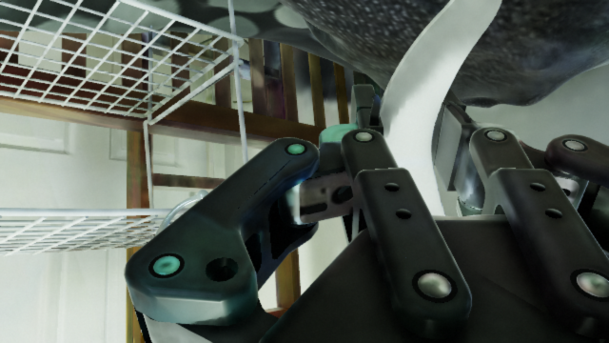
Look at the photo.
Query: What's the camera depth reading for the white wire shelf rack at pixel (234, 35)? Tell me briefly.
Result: I'd estimate 48.6 cm.
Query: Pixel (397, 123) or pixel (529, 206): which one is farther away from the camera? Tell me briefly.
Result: It's pixel (397, 123).
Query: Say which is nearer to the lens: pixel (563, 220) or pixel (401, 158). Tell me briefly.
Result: Pixel (563, 220) is closer to the camera.
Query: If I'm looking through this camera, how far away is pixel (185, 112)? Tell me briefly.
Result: Somewhere near 88.2 cm.
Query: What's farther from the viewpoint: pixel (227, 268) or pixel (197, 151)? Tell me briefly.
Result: It would be pixel (197, 151).
